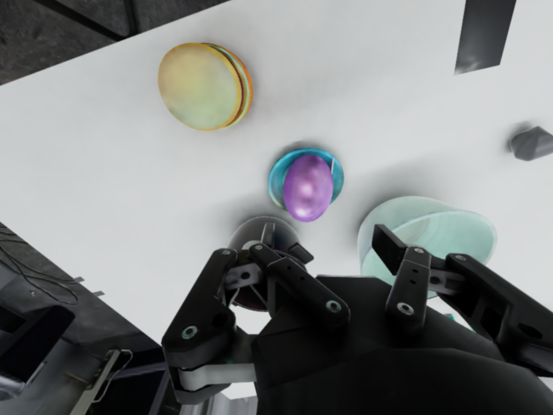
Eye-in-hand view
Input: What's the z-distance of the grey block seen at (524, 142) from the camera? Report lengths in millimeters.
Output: about 211 mm
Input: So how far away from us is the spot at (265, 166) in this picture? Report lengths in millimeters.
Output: about 250 mm
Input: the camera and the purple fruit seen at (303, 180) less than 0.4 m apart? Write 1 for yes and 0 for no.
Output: 1
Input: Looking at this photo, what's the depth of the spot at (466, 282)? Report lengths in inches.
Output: about 4.0 in
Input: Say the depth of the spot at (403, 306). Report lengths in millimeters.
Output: about 69 mm
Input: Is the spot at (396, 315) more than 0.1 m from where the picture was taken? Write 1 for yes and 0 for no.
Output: 0
